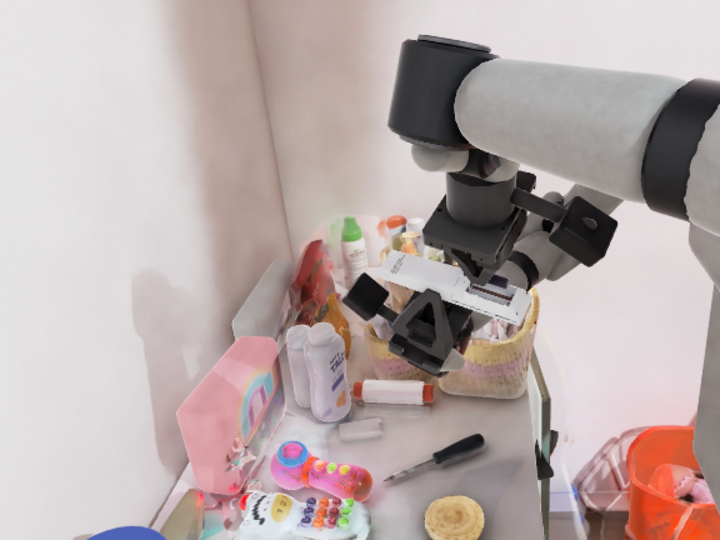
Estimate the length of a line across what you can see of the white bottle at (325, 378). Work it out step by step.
Actual size ≈ 5.7 cm
Opposite edges: (310, 380), (346, 376)
Size in the image = √((346 − 310)² + (380 − 376)²) = 36 px
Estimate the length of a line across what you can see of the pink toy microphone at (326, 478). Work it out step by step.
Actual size ≈ 14.5 cm
Opposite edges: (272, 457), (369, 496)
Size in the image = √((369 − 272)² + (496 − 457)²) = 105 px
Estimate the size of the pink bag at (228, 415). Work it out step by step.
Actual size ≈ 22.9 cm
Opposite edges: (193, 476), (273, 339)
Size in the image = √((273 − 193)² + (476 − 339)²) = 159 px
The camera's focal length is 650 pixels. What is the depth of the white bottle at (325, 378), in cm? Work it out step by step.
Distance from the camera = focal length × actual size ÷ size in the image = 650 × 5.7 ÷ 36 = 102.9 cm
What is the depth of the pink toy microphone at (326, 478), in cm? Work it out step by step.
Distance from the camera = focal length × actual size ÷ size in the image = 650 × 14.5 ÷ 105 = 89.8 cm
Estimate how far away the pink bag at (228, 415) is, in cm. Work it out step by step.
Distance from the camera = focal length × actual size ÷ size in the image = 650 × 22.9 ÷ 159 = 93.6 cm
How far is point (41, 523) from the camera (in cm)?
69.4
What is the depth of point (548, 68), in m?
0.34
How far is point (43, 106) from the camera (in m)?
0.71
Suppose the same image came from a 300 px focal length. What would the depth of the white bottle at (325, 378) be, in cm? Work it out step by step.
Distance from the camera = focal length × actual size ÷ size in the image = 300 × 5.7 ÷ 36 = 47.5 cm
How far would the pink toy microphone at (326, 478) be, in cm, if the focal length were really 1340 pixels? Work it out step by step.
Distance from the camera = focal length × actual size ÷ size in the image = 1340 × 14.5 ÷ 105 = 185.0 cm
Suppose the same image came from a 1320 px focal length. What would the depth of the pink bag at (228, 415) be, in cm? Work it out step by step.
Distance from the camera = focal length × actual size ÷ size in the image = 1320 × 22.9 ÷ 159 = 190.1 cm
